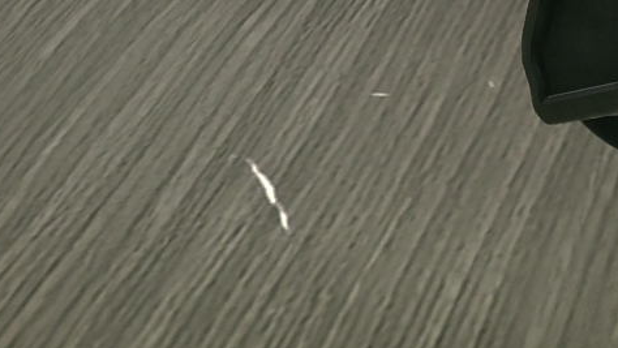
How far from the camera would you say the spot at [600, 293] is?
It's about 0.32 meters away.
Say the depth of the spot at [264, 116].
About 0.37 meters.
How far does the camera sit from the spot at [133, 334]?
Roughly 0.32 meters.
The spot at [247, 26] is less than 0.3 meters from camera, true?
no
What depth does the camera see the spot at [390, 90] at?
It's about 0.38 meters away.
